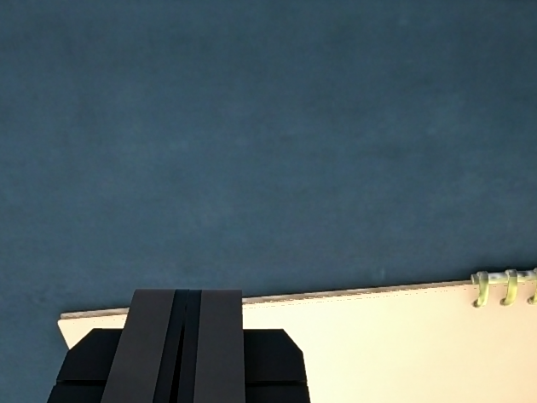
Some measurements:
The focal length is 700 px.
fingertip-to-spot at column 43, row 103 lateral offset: left: 5 cm
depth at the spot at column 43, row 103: 21 cm
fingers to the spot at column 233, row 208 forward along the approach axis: 14 cm
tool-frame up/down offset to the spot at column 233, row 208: down: 4 cm
